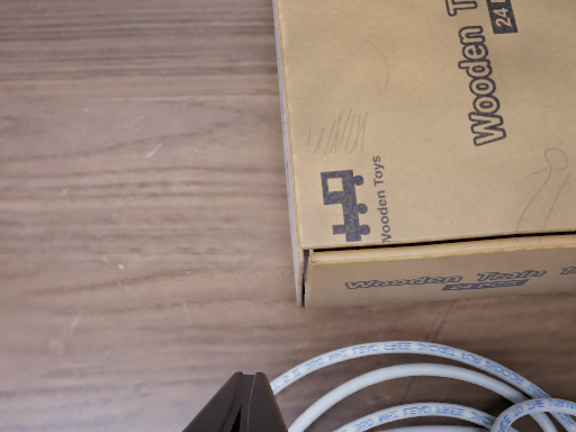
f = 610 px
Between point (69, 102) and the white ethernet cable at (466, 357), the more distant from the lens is point (69, 102).
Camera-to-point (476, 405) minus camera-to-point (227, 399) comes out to 15.2 centimetres.
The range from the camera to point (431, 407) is 23.1 centimetres.
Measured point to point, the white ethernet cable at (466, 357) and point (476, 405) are 2.0 centimetres apart.
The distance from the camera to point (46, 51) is 29.6 centimetres.
